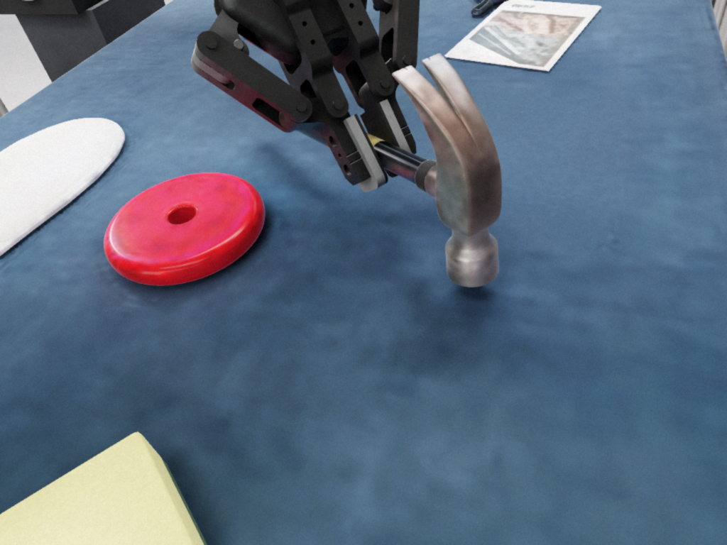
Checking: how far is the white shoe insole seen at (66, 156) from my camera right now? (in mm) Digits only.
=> 406
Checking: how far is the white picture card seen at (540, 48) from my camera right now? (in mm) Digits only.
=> 459
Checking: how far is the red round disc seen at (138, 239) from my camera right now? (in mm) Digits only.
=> 316
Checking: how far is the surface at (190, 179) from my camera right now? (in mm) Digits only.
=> 355
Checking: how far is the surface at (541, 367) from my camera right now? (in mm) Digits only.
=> 239
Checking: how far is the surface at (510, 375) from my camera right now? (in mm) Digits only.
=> 238
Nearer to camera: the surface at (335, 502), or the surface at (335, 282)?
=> surface at (335, 502)
